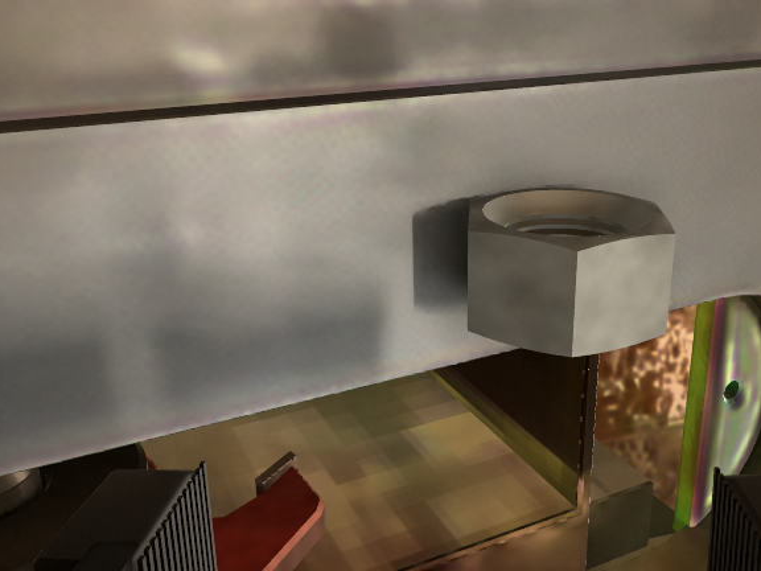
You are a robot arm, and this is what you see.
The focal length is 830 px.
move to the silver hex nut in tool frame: Right 1.7 cm, up 1.8 cm and forward 4.3 cm
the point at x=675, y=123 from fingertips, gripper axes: Right 4.3 cm, up 3.6 cm and forward 9.4 cm
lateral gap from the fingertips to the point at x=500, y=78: Right 0.7 cm
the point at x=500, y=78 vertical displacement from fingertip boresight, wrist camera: Up 4.5 cm
